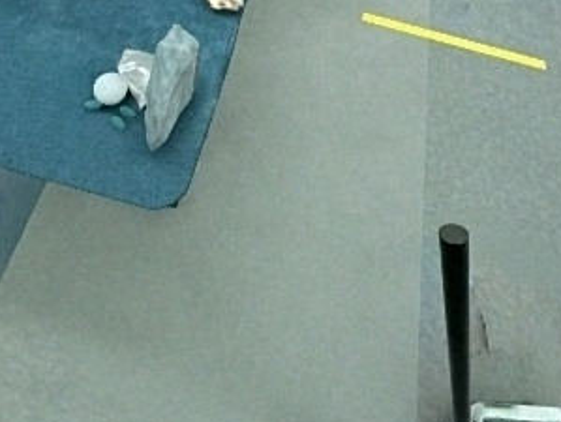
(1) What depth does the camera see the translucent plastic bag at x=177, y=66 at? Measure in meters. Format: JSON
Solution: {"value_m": 0.47}
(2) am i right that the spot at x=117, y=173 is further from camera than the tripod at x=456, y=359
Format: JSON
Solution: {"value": false}
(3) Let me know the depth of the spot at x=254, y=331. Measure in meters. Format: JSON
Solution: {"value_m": 1.29}
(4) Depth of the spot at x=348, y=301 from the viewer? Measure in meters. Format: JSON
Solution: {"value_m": 1.39}
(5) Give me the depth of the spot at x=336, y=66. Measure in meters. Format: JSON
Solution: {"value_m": 1.57}
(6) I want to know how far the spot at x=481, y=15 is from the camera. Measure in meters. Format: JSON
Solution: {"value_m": 1.81}
